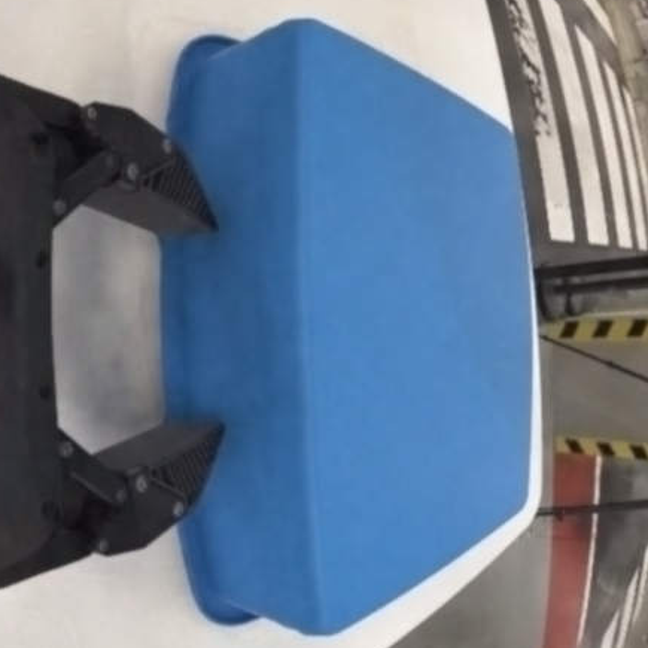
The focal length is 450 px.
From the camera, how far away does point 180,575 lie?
0.202 m

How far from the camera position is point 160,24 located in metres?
0.198

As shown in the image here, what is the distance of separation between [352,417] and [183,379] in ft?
0.258

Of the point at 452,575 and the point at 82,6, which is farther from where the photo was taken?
the point at 452,575

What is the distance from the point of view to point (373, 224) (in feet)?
0.596

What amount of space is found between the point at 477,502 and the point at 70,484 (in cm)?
20.5

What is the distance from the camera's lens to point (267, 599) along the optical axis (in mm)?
175

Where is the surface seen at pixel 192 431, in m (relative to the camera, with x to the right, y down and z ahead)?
(-0.051, 0.041, 0.167)

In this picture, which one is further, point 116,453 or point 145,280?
point 145,280

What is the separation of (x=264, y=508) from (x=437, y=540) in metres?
0.094

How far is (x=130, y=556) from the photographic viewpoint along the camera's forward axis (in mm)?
187

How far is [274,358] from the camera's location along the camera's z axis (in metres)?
0.164

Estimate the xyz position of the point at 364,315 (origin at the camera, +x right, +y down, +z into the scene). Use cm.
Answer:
(1.6, -0.4, 17.7)

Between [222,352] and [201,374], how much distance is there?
18mm

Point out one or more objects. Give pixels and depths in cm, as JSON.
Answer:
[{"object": "blue tray", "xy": [376, 207], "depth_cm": 18.3}]

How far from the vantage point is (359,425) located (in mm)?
174

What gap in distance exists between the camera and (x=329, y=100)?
16.8 cm

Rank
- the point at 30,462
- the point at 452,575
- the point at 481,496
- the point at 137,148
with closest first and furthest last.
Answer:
the point at 30,462
the point at 137,148
the point at 481,496
the point at 452,575
